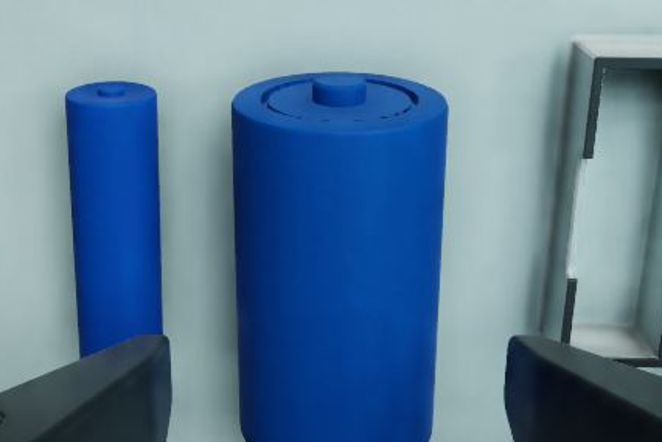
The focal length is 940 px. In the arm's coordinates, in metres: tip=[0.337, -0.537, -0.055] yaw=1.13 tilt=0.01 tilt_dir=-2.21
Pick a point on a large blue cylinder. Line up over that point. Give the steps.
Large blue cylinder: pixel (314, 360)
Where the gripper would land: (334, 311)
Offset right in the image: about -0.004 m
Offset up in the image: about -0.008 m
Image right, in the arm's axes = (cos(yaw), sin(yaw)) = (cos(1.13), sin(1.13)) = (0.427, 0.904)
Image up, in the arm's axes = (-sin(yaw), cos(yaw)) = (-0.904, 0.427)
Move = offset right * image right + offset up * image up = -0.004 * (0.427, 0.904) + (-0.008) * (-0.904, 0.427) = (0.006, -0.007) m
Goal = tip + move = (0.337, -0.537) + (0.006, -0.007) = (0.343, -0.544) m
Distance to move = sqrt(0.006^2 + (-0.007)^2) = 0.009 m
Lined up before the move (within 0.02 m)? 0.009 < 0.02, so yes
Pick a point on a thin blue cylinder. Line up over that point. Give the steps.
Thin blue cylinder: pixel (114, 179)
Where the gripper would land: (334, 311)
Offset right in the image: about -0.035 m
Offset up in the image: about 0.013 m
Image right, in the arm's axes = (cos(yaw), sin(yaw)) = (cos(1.13), sin(1.13)) = (0.427, 0.904)
Image up, in the arm's axes = (-sin(yaw), cos(yaw)) = (-0.904, 0.427)
Move = offset right * image right + offset up * image up = -0.035 * (0.427, 0.904) + 0.013 * (-0.904, 0.427) = (-0.027, -0.026) m
Goal = tip + move = (0.337, -0.537) + (-0.027, -0.026) = (0.310, -0.563) m
Distance to move = sqrt((-0.027)^2 + (-0.026)^2) = 0.037 m
Lined up before the move (within 0.02 m)? 0.037 >= 0.02, so no
